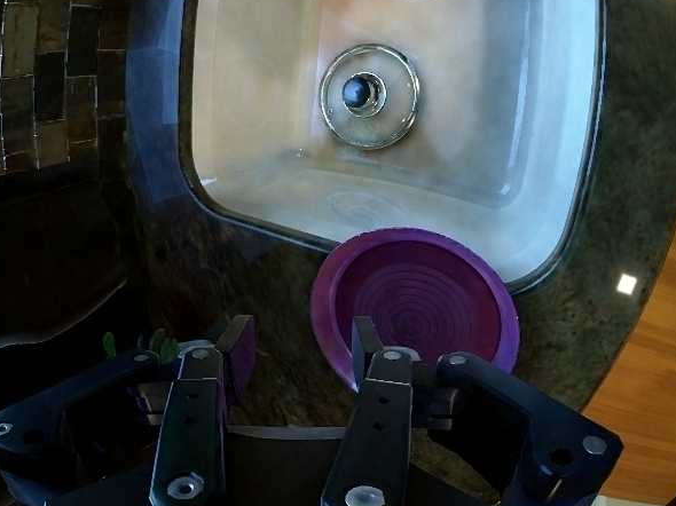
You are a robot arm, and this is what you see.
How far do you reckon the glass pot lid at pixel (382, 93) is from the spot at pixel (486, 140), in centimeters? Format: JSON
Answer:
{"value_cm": 14.9}
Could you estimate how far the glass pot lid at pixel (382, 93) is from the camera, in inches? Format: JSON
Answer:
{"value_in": 16.3}
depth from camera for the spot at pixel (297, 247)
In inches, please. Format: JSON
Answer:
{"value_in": 12.9}
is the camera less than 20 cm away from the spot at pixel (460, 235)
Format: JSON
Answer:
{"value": false}
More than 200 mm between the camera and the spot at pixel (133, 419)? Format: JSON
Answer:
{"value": false}
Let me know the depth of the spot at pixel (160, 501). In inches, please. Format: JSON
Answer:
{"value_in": 1.4}
